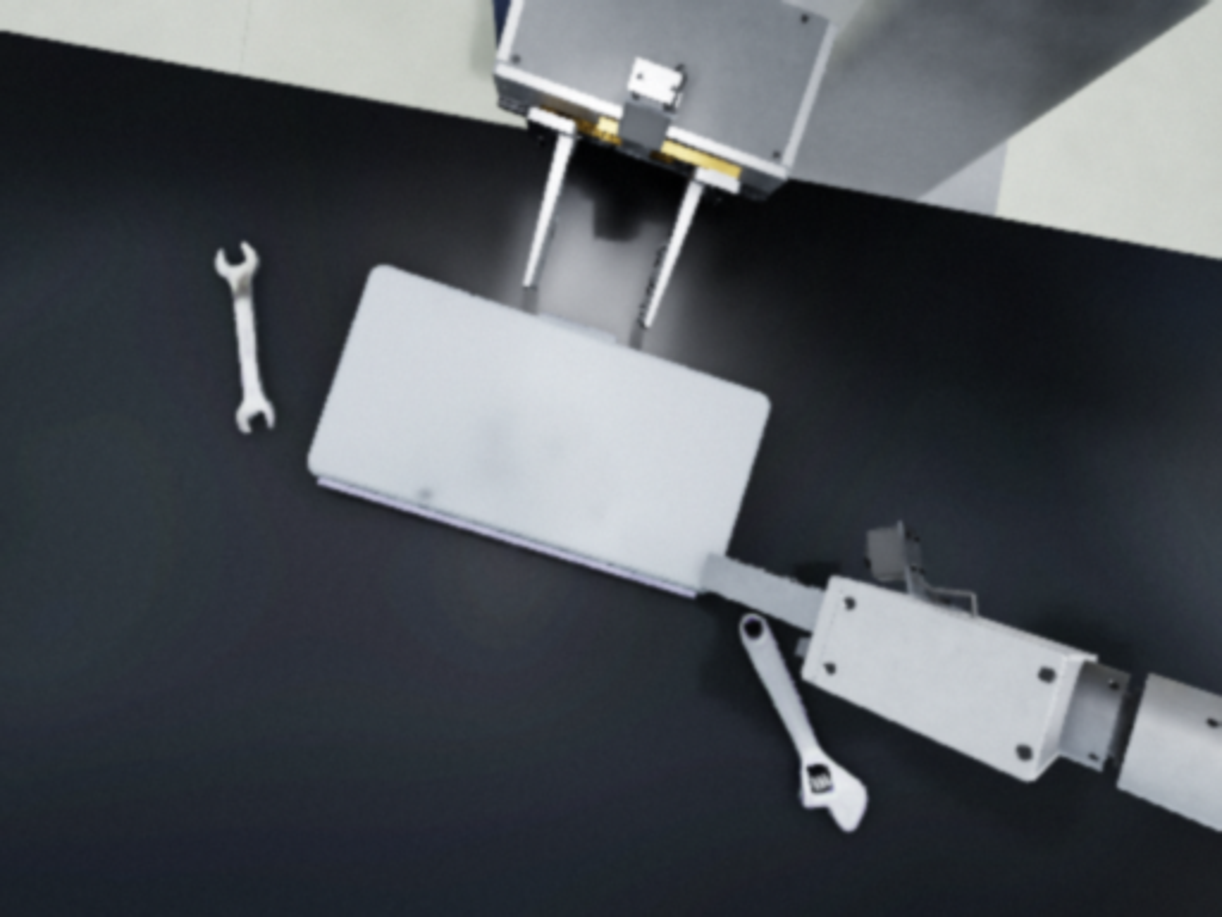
Input: Tell me the distance between the silver open end wrench at [244, 318] and the grey tool case at [449, 433].
Output: About 14.3 cm
Input: What's the actual width across the grey tool case?
Output: About 13.3 cm
Input: Report the longest visible dimension of the grey tool case.
Output: About 23.6 cm
Input: what is distance of the grey tool case to the camera
Output: About 38.0 cm
